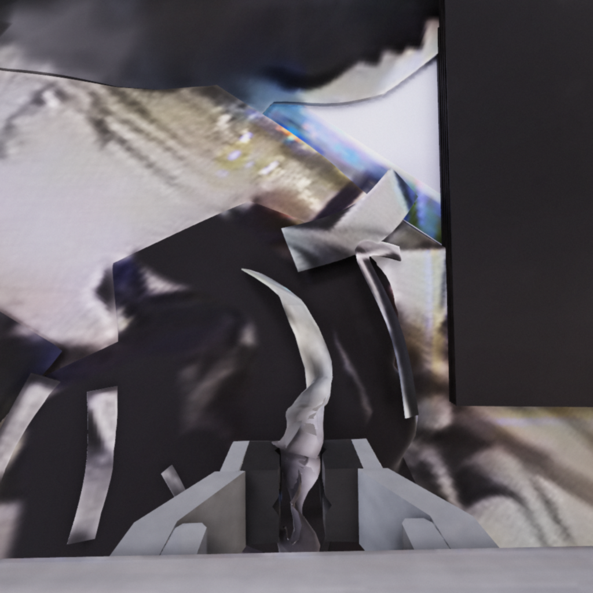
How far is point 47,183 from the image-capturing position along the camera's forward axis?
16.0 centimetres

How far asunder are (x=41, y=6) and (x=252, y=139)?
5.57 inches

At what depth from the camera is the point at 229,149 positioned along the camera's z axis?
6.22 inches

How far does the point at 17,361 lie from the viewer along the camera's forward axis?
0.152 meters

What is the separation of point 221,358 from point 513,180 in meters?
0.184

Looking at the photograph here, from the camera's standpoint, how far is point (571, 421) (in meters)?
0.151

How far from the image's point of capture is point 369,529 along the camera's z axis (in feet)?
0.203

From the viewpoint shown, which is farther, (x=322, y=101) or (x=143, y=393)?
(x=322, y=101)

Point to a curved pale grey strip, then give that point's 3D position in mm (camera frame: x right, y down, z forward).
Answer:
(305, 414), at (3, 34, 77)

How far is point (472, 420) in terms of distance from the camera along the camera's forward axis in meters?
0.152

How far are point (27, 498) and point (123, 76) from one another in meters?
0.245

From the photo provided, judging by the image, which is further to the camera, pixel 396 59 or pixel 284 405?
pixel 396 59

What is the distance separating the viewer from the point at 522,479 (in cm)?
15.1

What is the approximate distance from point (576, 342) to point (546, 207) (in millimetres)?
75

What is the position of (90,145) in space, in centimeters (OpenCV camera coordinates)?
(-12.3, -9.1, 16.0)

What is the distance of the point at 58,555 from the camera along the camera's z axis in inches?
5.47

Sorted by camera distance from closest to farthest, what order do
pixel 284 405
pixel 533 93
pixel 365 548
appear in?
pixel 365 548
pixel 284 405
pixel 533 93

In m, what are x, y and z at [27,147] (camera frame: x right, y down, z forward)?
(-0.162, -0.089, 0.160)
